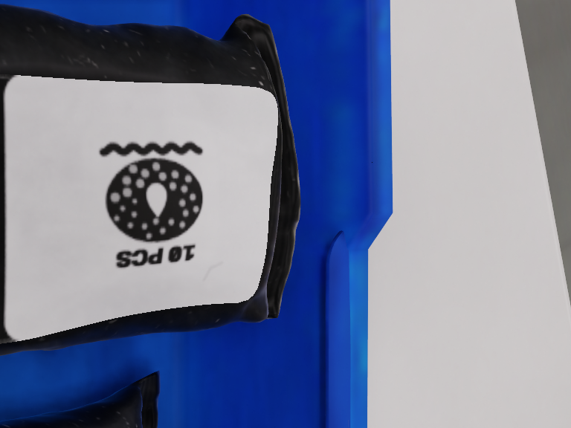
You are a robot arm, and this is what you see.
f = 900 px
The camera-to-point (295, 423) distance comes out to 29.3 cm.
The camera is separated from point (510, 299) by 45.9 cm.
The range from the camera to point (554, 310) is 48.6 cm.
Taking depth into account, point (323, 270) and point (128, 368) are 7.7 cm apart.
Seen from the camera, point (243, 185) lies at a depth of 21.2 cm.
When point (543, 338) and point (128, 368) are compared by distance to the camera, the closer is point (128, 368).
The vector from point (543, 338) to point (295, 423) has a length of 23.1 cm.
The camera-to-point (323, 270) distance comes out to 28.5 cm.
